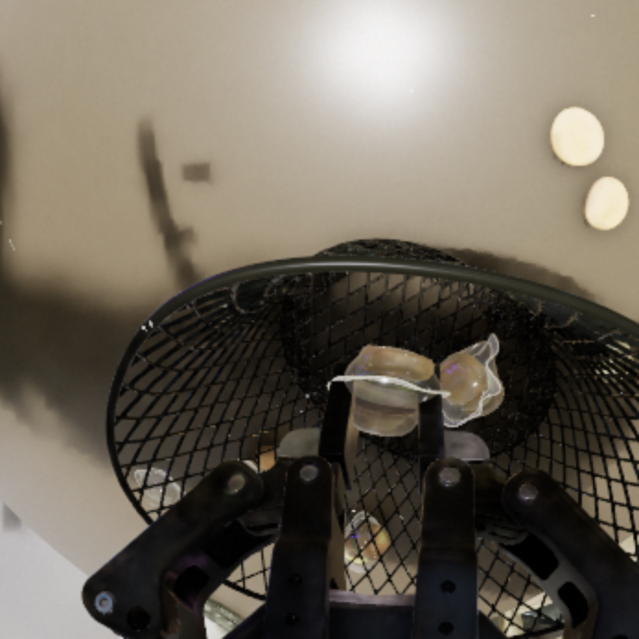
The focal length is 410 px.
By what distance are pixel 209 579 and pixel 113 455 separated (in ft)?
0.165

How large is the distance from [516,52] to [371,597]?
7.41 inches

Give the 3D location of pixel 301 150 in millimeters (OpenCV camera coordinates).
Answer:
(-10, -74, 171)

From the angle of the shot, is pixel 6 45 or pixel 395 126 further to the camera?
pixel 6 45

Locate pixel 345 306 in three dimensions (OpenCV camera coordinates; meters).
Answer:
(0.012, -0.006, 0.198)

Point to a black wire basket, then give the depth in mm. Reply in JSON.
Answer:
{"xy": [542, 297], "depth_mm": 66}

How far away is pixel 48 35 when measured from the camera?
0.598 feet

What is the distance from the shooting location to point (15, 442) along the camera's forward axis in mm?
417

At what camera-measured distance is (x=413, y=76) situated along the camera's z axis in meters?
0.143

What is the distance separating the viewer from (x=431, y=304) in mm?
185

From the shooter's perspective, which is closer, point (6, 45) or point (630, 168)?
point (630, 168)

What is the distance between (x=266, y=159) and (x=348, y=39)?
65 mm

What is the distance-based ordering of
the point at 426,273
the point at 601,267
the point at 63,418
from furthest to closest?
the point at 63,418, the point at 601,267, the point at 426,273

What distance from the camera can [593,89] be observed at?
12.2 centimetres

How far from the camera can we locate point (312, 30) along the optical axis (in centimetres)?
14.6

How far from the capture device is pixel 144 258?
222mm

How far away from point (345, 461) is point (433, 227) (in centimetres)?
10.8

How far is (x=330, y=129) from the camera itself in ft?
0.535
